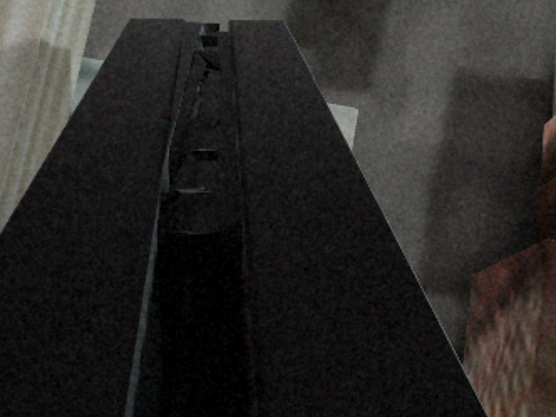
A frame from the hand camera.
- the surface at (444,42) camera depth: 14.5 cm
- viewer distance to the surface at (334,7): 14.5 cm
- sensor-to-surface at (91,62) distance: 11.5 cm
